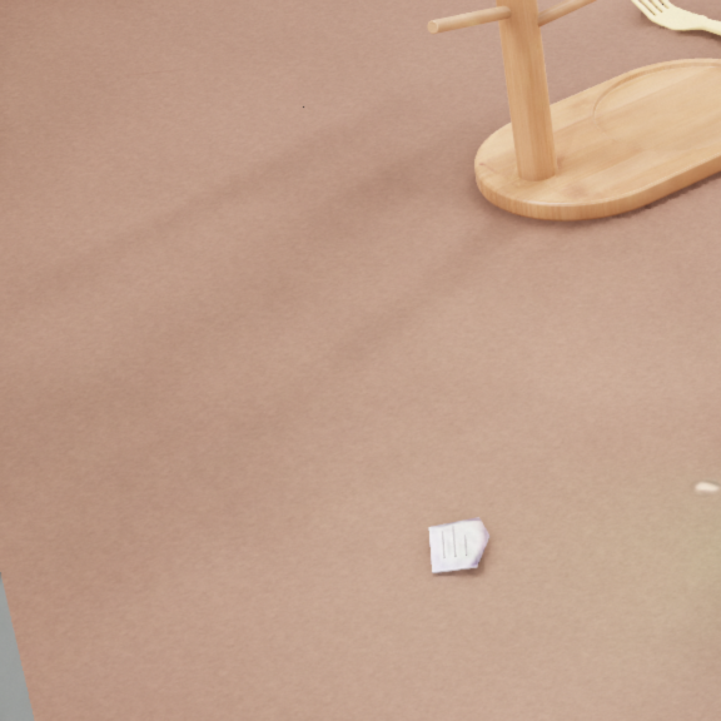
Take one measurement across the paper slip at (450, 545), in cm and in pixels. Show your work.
Physical span ≈ 3.0 cm
Endpoints: (430, 548), (487, 541)
Apparent span = √((487 - 430)² + (548 - 541)²) = 57 px
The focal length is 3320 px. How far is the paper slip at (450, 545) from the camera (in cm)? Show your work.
Depth = focal length · physical span / apparent span = 3320 · 3.0 / 57 = 174.7 cm
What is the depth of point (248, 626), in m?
1.682
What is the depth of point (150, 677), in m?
1.652
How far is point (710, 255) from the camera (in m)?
1.962
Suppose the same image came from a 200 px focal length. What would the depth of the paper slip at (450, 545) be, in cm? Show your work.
Depth = focal length · physical span / apparent span = 200 · 3.0 / 57 = 10.5 cm
